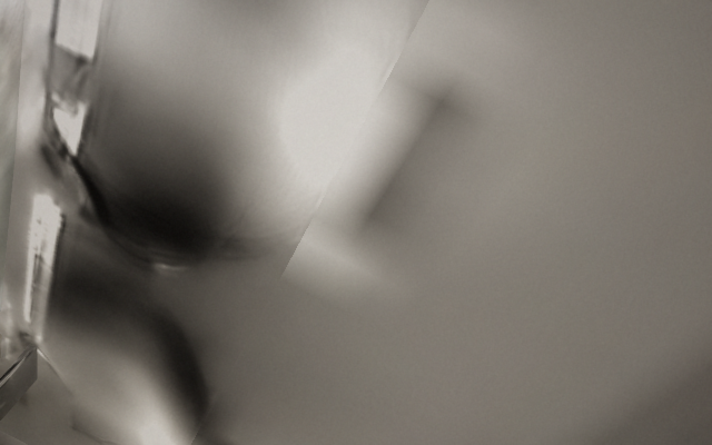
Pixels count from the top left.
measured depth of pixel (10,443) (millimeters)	1128
